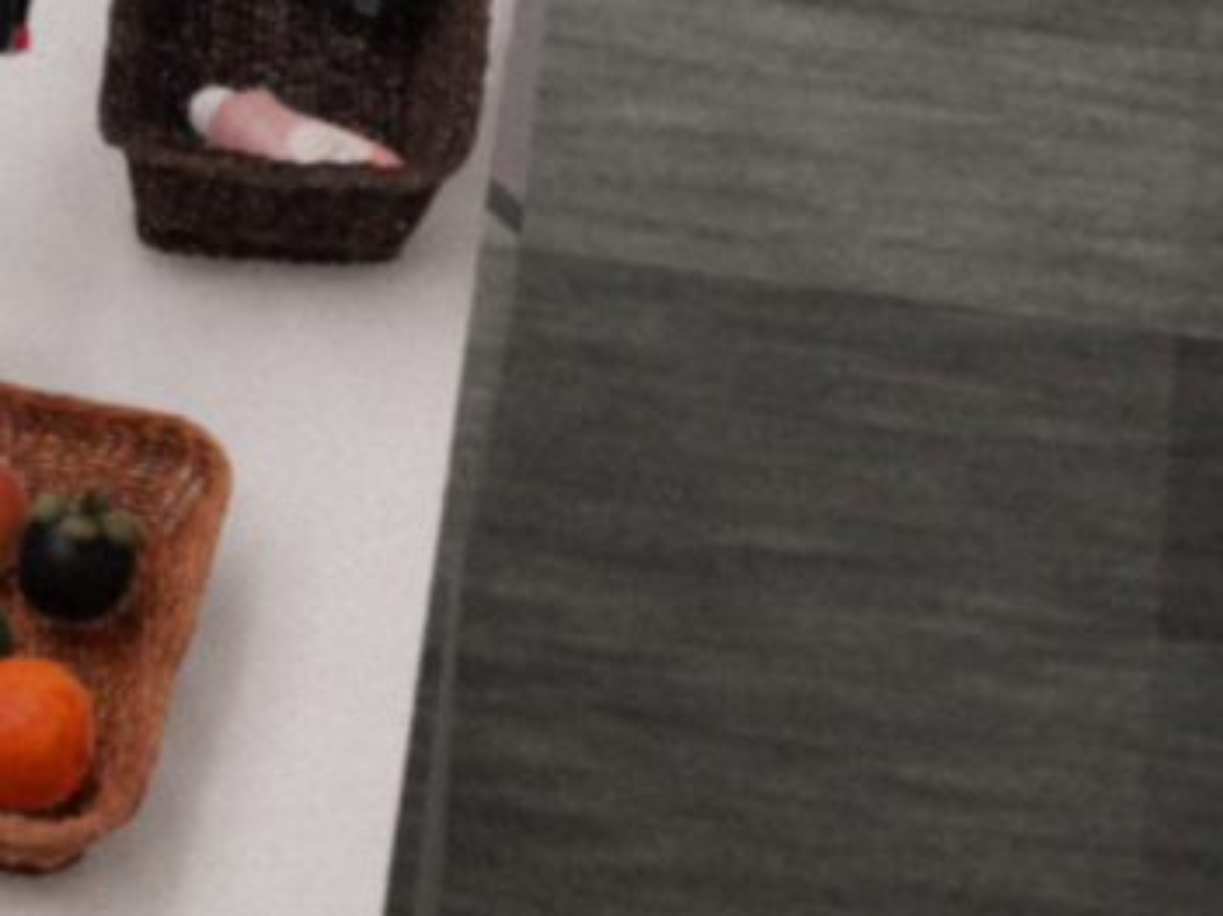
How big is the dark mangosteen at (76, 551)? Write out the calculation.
Real size ≈ 6.4 cm
Edges: (76, 498), (76, 626)
Size in the image = 626 − 498 = 128 px
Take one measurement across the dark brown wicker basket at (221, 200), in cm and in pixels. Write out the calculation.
Real size ≈ 20.2 cm
Edges: (109, 3), (487, 48)
Size in the image = √((487 − 109)² + (48 − 3)²) = 381 px
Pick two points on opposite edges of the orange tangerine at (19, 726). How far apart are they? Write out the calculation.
Real size ≈ 7.3 cm
Edges: (19, 659), (19, 807)
Size in the image = 807 − 659 = 148 px
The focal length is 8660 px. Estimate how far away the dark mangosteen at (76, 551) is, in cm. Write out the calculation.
Depth = focal length × real size / size in the image = 8660 × 6.4 / 128 = 433.0 cm
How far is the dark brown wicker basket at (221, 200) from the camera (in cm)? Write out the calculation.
Depth = focal length × real size / size in the image = 8660 × 20.2 / 381 = 459.1 cm
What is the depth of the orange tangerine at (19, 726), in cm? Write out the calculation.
Depth = focal length × real size / size in the image = 8660 × 7.3 / 148 = 427.1 cm
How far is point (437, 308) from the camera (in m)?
4.593
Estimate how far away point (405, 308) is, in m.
4.592
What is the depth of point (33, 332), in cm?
456.5
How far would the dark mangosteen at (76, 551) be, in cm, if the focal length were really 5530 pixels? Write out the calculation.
Depth = focal length × real size / size in the image = 5530 × 6.4 / 128 = 276.5 cm
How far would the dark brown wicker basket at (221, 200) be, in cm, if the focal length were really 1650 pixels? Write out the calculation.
Depth = focal length × real size / size in the image = 1650 × 20.2 / 381 = 87.5 cm
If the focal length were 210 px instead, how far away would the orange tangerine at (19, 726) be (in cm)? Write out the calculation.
Depth = focal length × real size / size in the image = 210 × 7.3 / 148 = 10.4 cm
